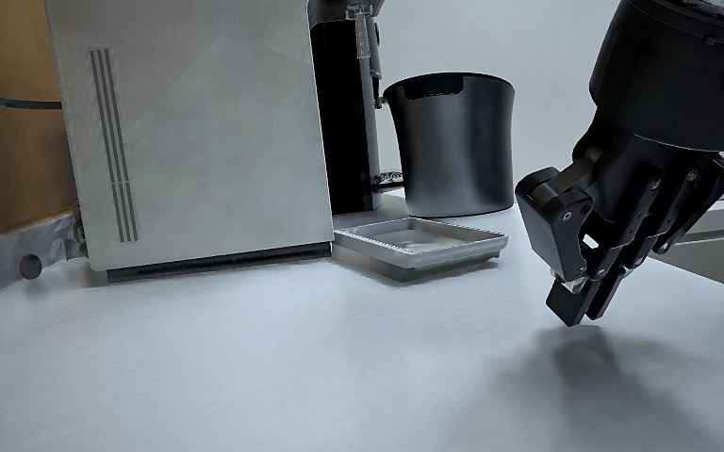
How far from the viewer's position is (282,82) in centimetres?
59.5

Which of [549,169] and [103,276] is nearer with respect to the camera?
[549,169]

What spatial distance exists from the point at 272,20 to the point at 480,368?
0.41 metres

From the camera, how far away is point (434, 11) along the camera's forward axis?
1.70 m

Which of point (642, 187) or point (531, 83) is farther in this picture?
point (531, 83)

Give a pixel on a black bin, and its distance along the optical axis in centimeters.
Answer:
(437, 84), 76.6 centimeters

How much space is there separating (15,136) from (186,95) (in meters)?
0.34

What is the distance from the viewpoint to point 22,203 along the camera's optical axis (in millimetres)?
789

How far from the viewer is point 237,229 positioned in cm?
61.3

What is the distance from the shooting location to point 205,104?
23.36 inches

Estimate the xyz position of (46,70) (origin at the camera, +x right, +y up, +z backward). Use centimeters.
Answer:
(-45.6, 22.5, -91.2)

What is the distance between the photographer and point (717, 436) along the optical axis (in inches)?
8.87

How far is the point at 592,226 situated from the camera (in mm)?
306

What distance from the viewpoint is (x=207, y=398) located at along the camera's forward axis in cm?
31.0

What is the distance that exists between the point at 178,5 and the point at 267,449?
45.7cm

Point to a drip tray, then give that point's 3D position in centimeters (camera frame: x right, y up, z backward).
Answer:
[400,259], at (3.0, -2.7, -50.0)

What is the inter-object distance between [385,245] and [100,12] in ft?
1.10

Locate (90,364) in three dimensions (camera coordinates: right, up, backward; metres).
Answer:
(-0.165, -0.084, -0.382)

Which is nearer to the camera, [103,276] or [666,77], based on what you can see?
[666,77]
